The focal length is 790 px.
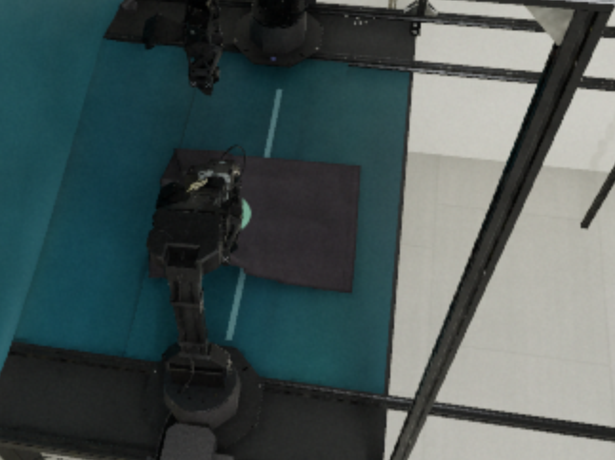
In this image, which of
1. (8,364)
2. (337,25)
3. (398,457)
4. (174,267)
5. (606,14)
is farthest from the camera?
(337,25)

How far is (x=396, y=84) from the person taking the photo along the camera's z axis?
185.8 cm

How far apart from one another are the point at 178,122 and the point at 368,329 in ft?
2.14

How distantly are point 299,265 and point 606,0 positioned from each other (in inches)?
43.67

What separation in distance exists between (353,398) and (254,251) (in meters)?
0.36

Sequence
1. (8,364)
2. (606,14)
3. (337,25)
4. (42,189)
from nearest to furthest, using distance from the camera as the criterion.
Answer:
(606,14)
(8,364)
(42,189)
(337,25)

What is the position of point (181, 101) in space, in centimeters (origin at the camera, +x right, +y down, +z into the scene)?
(-28.9, -29.2, 180.7)

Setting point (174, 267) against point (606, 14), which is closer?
point (606, 14)

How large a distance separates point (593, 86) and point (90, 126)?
112.7 cm

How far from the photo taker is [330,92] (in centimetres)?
183.7

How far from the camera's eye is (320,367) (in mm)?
1437

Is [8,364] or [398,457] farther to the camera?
[8,364]

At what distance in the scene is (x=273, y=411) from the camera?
4.541ft

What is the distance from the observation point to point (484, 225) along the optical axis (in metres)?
0.68

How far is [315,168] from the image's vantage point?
170.1cm

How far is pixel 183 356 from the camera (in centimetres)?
121.5

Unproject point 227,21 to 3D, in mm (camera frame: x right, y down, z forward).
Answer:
(-200, -508, 1966)

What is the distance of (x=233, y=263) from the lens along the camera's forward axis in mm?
1497

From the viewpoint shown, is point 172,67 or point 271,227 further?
point 172,67

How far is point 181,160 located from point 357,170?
1.226 feet

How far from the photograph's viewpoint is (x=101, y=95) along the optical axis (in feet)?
5.93

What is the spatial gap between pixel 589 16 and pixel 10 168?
46.33 inches

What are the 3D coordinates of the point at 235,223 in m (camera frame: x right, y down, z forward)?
(-0.130, -0.011, 1.403)
